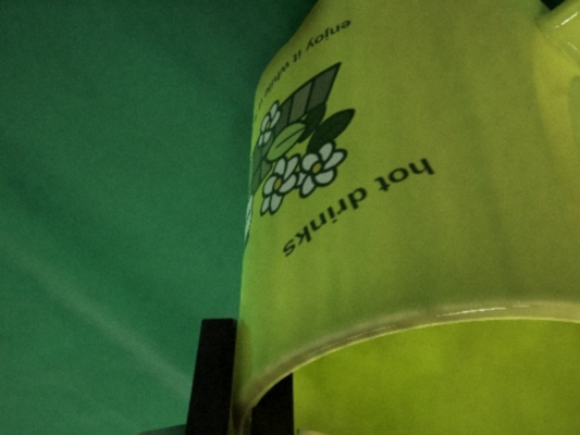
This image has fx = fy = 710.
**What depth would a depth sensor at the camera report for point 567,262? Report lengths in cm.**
Approximately 10.3 centimetres

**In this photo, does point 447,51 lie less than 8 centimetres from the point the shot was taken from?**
No

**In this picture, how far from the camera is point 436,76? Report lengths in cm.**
Approximately 13.1 centimetres

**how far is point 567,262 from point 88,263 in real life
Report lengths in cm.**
Approximately 17.4 centimetres

